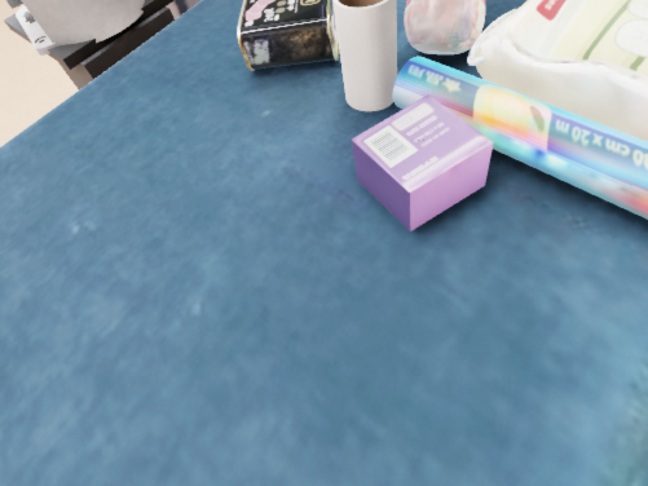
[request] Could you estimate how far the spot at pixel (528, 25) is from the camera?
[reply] 0.316 m
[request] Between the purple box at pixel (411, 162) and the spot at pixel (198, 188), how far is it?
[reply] 0.188 m
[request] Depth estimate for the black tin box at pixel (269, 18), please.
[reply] 0.412 m
